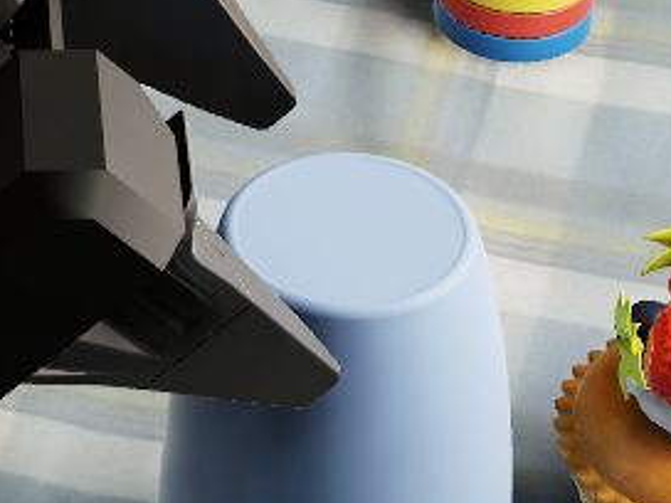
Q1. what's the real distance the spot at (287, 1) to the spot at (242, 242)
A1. About 254 millimeters

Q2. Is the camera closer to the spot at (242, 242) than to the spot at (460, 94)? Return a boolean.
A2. True

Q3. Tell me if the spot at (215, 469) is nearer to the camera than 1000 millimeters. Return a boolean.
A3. True

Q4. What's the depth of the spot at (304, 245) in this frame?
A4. About 660 millimeters

